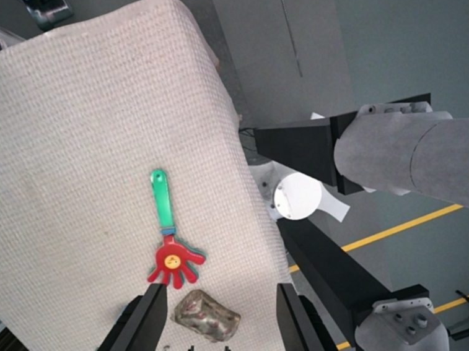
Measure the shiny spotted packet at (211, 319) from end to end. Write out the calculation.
Physical size ≈ 14.8 cm
Edge pixels: (180, 301), (235, 333)
Apparent size = √((235 − 180)² + (333 − 301)²) = 64 px
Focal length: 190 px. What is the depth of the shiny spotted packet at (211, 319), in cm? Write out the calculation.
Depth = focal length × physical size ÷ apparent size = 190 × 14.8 ÷ 64 = 43.9 cm
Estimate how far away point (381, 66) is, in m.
1.071
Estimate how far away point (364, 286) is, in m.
0.564
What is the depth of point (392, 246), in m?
1.345
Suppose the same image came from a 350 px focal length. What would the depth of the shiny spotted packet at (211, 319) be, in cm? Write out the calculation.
Depth = focal length × physical size ÷ apparent size = 350 × 14.8 ÷ 64 = 80.9 cm
